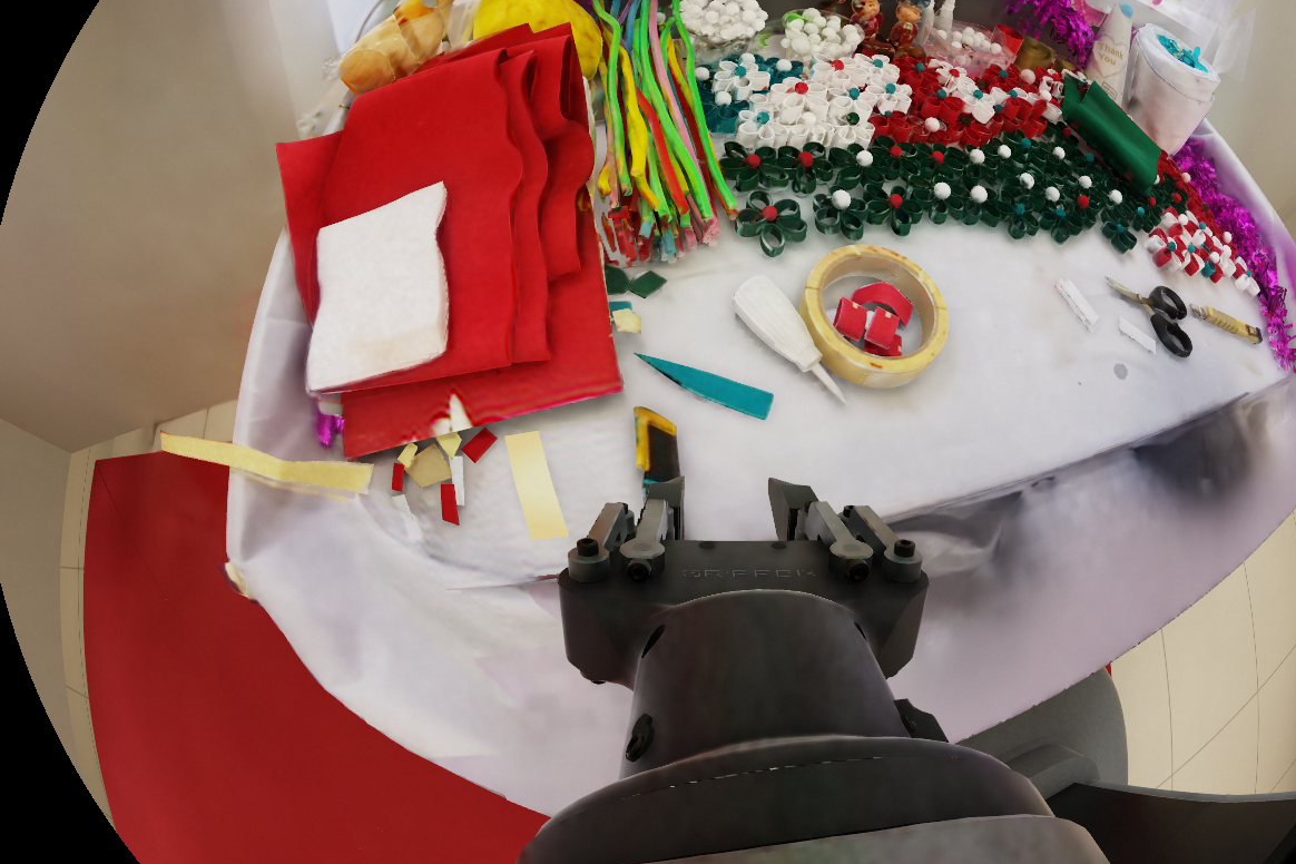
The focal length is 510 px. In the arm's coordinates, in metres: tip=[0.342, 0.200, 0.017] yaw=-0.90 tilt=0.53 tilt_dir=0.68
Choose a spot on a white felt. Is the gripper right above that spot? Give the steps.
White felt: at (360, 311)
Where the gripper would land: (722, 498)
Gap right in the image: about -0.220 m
Gap up in the image: about 0.089 m
Image right, in the arm's axes = (cos(yaw), sin(yaw)) = (cos(-0.90), sin(-0.90)) = (0.622, -0.783)
Image up, in the arm's axes = (-sin(yaw), cos(yaw)) = (0.783, 0.622)
Move = gap right * image right + gap up * image up = -0.220 * (0.622, -0.783) + 0.089 * (0.783, 0.622) = (-0.067, 0.228) m
Goal = tip + move = (0.342, 0.200) + (-0.067, 0.228) = (0.275, 0.428) m
Distance to move = sqrt((-0.067)^2 + 0.228^2) = 0.238 m
Lined up (within 0.02 m)? 0.238 >= 0.02, so no
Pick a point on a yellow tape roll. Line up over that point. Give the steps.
Yellow tape roll: at (926, 298)
Where the gripper would land: (722, 498)
Gap right in the image: about 0.128 m
Gap up in the image: about 0.122 m
Image right, in the arm's axes = (cos(yaw), sin(yaw)) = (cos(-0.90), sin(-0.90)) = (0.622, -0.783)
Image up, in the arm's axes = (-sin(yaw), cos(yaw)) = (0.783, 0.622)
Move = gap right * image right + gap up * image up = 0.128 * (0.622, -0.783) + 0.122 * (0.783, 0.622) = (0.175, -0.024) m
Goal = tip + move = (0.342, 0.200) + (0.175, -0.024) = (0.517, 0.176) m
Distance to move = sqrt(0.175^2 + (-0.024)^2) = 0.177 m
Lined up to begin with (within 0.02 m)? 0.177 >= 0.02, so no
